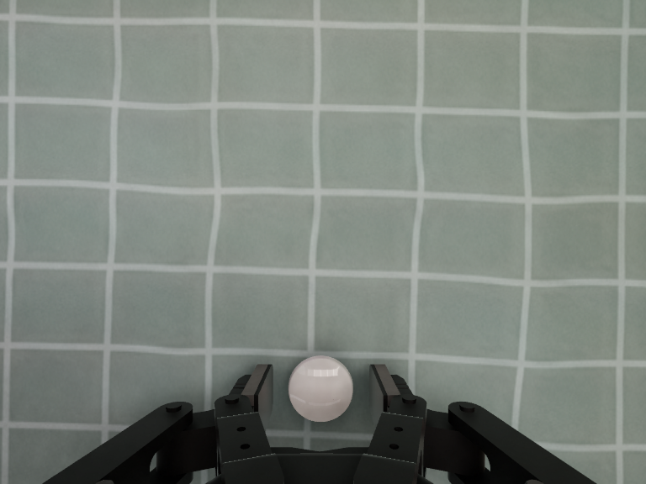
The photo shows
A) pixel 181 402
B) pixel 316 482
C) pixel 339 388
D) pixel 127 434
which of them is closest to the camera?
pixel 316 482

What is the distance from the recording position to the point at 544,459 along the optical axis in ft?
0.327

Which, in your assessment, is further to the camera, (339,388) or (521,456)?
(339,388)

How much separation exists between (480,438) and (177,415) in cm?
9.4

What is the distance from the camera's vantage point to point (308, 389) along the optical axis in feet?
0.553

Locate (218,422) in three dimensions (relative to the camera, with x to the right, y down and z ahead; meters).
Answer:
(-0.030, 0.052, 0.109)

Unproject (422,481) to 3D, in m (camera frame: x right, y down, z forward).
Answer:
(0.024, 0.058, 0.092)

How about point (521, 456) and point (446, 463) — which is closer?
point (521, 456)

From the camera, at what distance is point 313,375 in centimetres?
16.9

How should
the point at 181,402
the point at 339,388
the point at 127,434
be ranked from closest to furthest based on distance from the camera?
1. the point at 127,434
2. the point at 181,402
3. the point at 339,388

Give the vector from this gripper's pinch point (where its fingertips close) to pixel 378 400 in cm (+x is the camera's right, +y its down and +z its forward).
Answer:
(2.3, -0.3, -2.1)

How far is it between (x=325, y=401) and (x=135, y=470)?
0.084 m

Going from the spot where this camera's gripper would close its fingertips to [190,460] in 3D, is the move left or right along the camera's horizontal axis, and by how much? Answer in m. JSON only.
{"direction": "left", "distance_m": 0.042}

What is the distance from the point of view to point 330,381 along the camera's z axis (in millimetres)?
169

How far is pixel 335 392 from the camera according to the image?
16.9cm

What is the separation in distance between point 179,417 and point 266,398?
4.4cm

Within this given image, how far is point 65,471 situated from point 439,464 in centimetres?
10.8

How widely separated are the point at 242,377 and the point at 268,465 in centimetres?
8.8

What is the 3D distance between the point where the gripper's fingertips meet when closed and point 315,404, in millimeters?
8

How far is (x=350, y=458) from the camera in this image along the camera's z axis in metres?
0.102

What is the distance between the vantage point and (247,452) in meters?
0.094

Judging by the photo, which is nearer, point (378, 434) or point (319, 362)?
point (378, 434)

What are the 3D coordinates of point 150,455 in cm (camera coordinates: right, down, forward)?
(-4.9, 6.1, 10.9)

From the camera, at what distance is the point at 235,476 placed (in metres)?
0.081

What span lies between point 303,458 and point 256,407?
44 mm

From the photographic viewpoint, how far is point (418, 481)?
93mm
